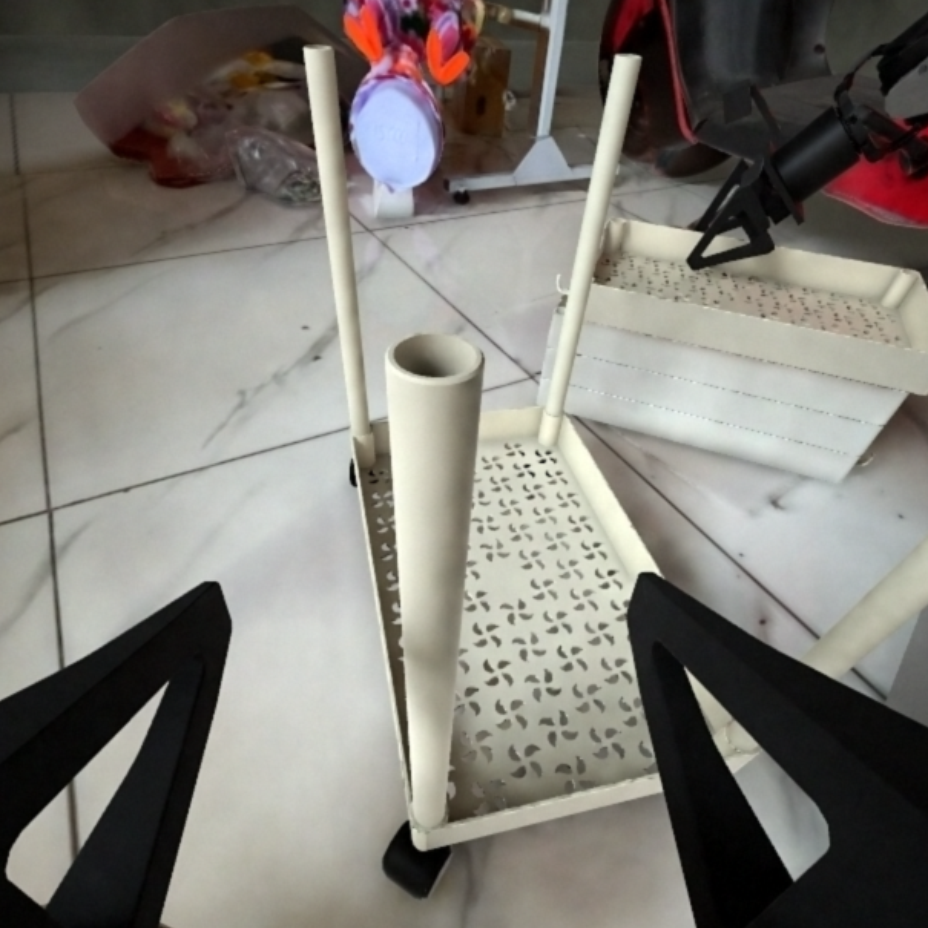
Q: How far does the TCP still need to travel forward to reach the level of the point at (816, 661)? Answer in a sentence.
A: Along the gripper's pointing direction, the point at (816, 661) lies ahead of the fingertips by 5.5 cm.
Q: From this vantage point, how far off is the point at (479, 687)? Answer in a sentence.
A: In camera coordinates, the point at (479, 687) has a depth of 33.9 cm.
Q: For alignment with the point at (816, 661), would you move the gripper left or right? Answer in a sentence.
A: The point at (816, 661) lies to the gripper's right.
Q: Is the point at (563, 476) less than 20 cm from the gripper's fingertips? True or false?
A: false
Q: Need the left-right offset of the point at (479, 687) wrt the fingertips. Answer in a sentence.
A: The left/right gap between the gripper fingers and the point at (479, 687) measures 2.2 cm to the right.
